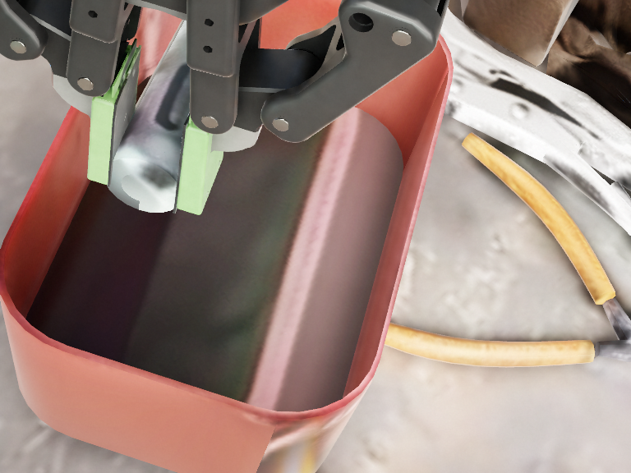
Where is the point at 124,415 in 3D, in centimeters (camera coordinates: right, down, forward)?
(-6.1, 5.7, 47.8)

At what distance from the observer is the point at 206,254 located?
54.2 cm

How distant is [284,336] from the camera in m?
0.527

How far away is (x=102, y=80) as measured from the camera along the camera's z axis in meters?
0.382

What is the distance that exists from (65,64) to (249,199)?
17.9 cm

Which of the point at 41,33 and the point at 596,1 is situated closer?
the point at 41,33

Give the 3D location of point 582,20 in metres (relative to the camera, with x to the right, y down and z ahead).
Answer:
(0.118, -0.095, 0.658)

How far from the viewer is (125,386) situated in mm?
459

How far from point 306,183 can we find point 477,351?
91 millimetres

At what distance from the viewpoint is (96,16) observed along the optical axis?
1.177 ft

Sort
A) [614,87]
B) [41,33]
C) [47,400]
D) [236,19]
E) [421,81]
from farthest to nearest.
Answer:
[614,87], [421,81], [47,400], [41,33], [236,19]

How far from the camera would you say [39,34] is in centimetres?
37.8

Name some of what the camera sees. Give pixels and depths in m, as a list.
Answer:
- orange handled pliers (583, 263): 0.592 m

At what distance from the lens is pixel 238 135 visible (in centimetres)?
39.5

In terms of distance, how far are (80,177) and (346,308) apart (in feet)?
0.353

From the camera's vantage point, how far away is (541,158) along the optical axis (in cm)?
62.9

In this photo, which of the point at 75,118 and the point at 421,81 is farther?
the point at 421,81

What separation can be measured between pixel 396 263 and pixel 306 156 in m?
0.091
